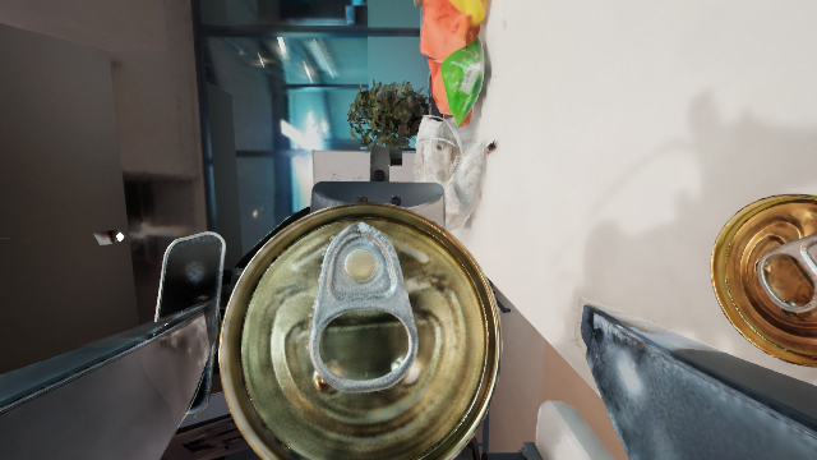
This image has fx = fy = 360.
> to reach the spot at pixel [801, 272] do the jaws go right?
Yes
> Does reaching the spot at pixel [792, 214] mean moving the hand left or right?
Right
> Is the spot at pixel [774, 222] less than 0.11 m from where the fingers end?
No
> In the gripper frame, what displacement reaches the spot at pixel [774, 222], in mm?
128 mm to the right, 16 mm up, 42 mm forward
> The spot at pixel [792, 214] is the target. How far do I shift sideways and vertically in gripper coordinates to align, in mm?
128 mm to the right, 20 mm up
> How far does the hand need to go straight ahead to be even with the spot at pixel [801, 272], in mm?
30 mm
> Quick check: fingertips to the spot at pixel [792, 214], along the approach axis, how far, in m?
0.037 m
